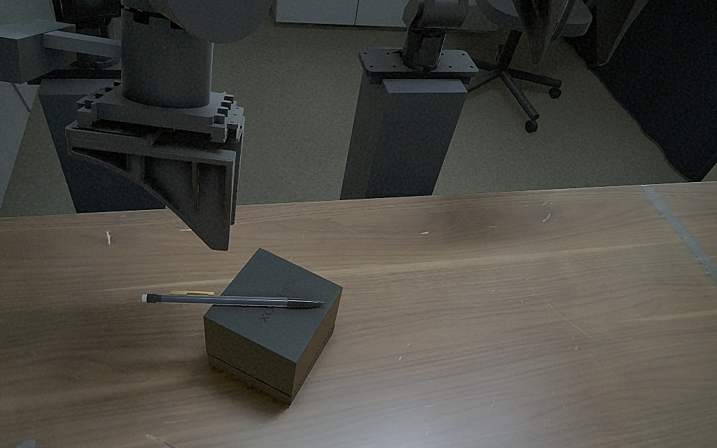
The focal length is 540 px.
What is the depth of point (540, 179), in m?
2.186
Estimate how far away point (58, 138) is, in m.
0.784
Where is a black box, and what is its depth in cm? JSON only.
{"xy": [255, 331], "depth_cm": 44.3}
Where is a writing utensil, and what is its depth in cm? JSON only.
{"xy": [172, 298], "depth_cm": 44.4}
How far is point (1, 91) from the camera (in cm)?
172.8
